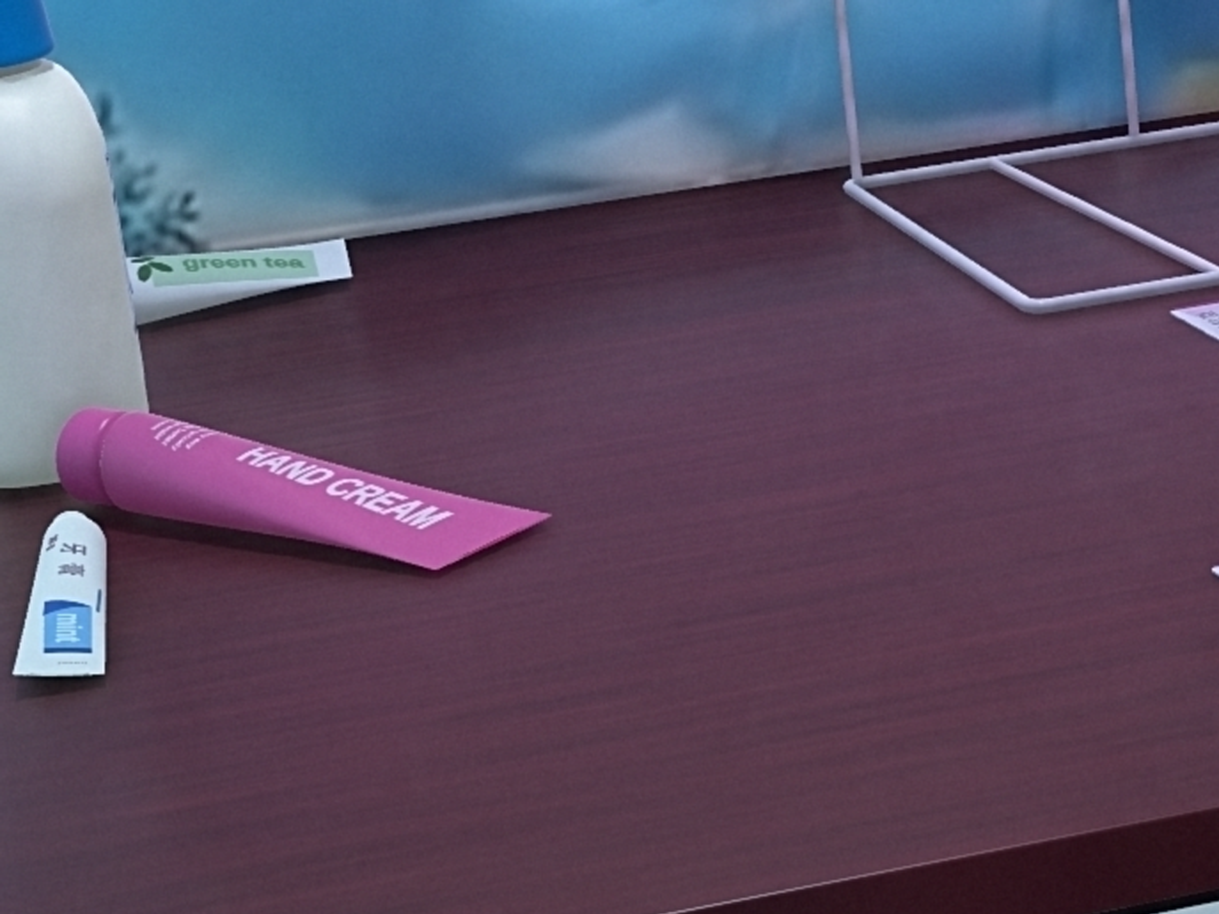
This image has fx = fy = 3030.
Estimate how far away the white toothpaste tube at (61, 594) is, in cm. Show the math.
Real size ~ 1.9 cm
Opposite edges: (32, 594), (106, 596)
Size in the image = sqrt((106 - 32)**2 + (596 - 594)**2) = 74 px
Distance = focal length * real size / size in the image = 3030 * 1.9 / 74 = 77.8 cm
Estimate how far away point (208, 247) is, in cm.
119.0
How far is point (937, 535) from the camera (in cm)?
82.2
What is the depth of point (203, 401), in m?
1.004
